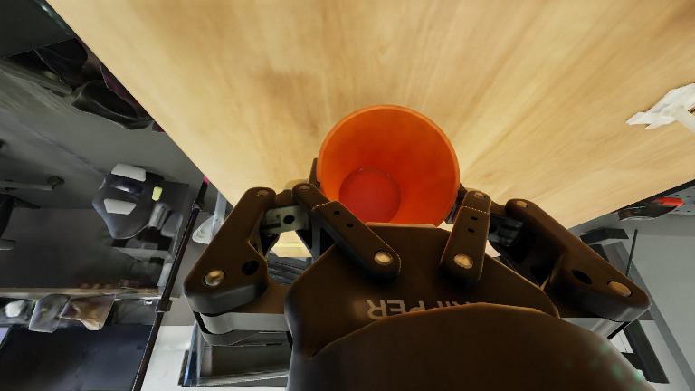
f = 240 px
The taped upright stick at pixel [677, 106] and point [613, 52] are 0.10 m apart.
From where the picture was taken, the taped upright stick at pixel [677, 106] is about 0.19 m away.
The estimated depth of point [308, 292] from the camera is 0.07 m.
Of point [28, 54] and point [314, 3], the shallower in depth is point [314, 3].
